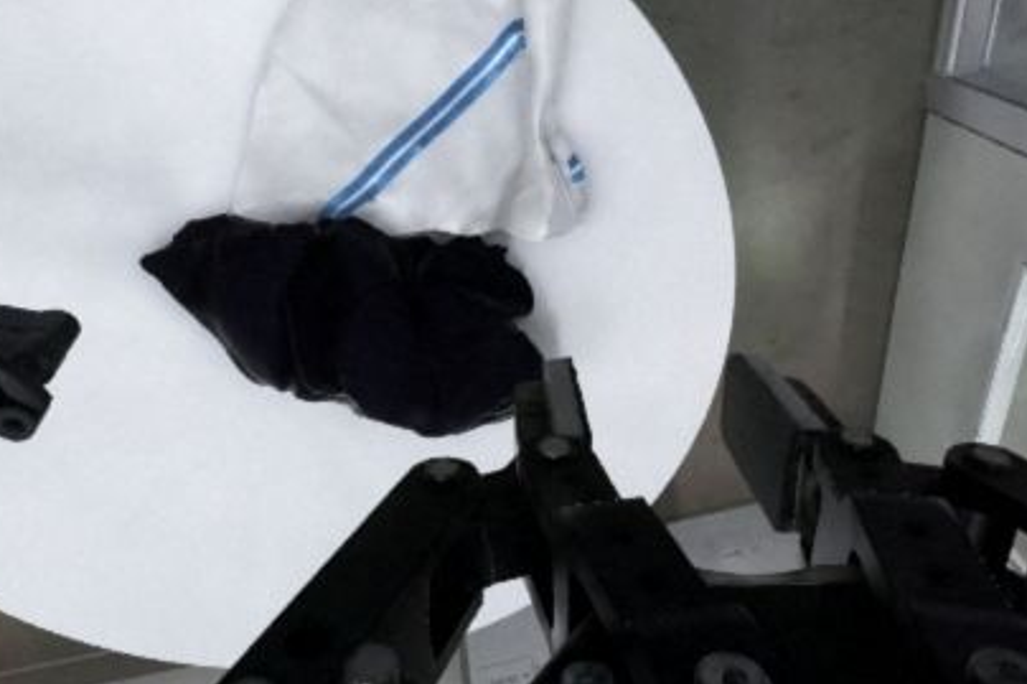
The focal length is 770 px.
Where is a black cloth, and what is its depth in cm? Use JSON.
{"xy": [273, 306], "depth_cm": 59.3}
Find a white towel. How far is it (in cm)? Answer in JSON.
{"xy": [385, 26], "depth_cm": 55.9}
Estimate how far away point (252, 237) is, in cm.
58.2
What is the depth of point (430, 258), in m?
0.631
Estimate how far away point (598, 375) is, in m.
0.777
